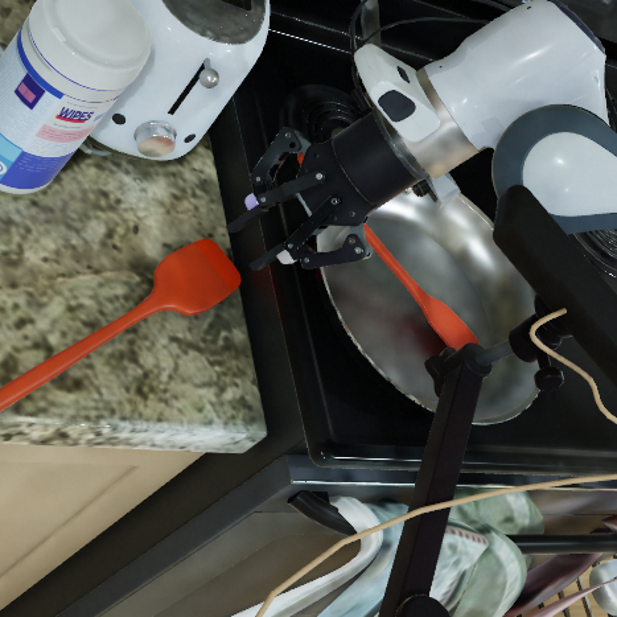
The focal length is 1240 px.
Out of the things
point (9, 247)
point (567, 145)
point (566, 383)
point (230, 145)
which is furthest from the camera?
point (566, 383)

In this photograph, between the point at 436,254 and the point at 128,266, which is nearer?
the point at 128,266

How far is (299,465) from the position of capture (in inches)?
48.14

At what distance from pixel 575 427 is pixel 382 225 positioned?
32.4 centimetres

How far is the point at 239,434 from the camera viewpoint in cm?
121.5

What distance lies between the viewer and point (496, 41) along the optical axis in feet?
3.309

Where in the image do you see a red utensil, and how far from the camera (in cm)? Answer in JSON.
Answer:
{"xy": [205, 280], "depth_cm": 126.7}

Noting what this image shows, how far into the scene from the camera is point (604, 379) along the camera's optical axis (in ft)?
4.927

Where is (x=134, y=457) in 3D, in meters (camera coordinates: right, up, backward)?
(-0.179, -0.153, -1.291)

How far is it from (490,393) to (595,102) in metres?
0.411

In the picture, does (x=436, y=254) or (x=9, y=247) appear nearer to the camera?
(x=9, y=247)

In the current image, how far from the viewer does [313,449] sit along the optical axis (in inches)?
46.35

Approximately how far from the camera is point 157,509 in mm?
1405

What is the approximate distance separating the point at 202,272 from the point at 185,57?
22.6 cm

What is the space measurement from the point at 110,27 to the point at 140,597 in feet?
2.333

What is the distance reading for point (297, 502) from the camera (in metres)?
1.236

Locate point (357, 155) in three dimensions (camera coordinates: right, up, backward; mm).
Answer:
(42, 131, -1050)

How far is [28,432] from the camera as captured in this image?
1.103 meters

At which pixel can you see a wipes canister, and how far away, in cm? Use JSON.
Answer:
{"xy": [23, 118], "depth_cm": 110.1}
